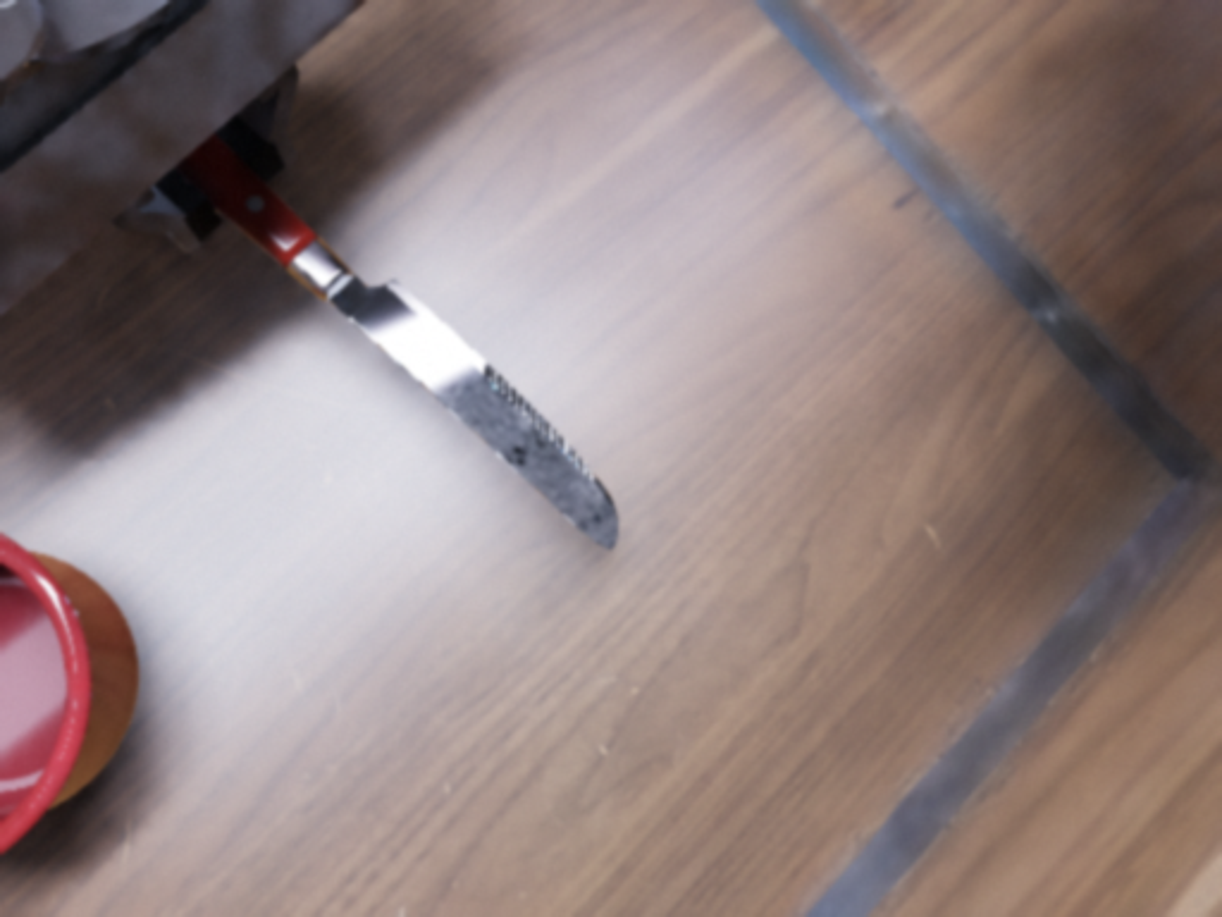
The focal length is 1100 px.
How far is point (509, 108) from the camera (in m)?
0.397
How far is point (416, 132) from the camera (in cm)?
39.0
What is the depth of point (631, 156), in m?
0.403
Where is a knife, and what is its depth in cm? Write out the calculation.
Location: (242, 185)
Edge pixels: (393, 357), (432, 313)
Size in pixels = sqrt((432 - 393)^2 + (357 - 313)^2) = 59 px
Physical size ≈ 1.8 cm
Distance = focal length * physical size / size in pixels = 1100 * 1.8 / 59 = 33.6 cm
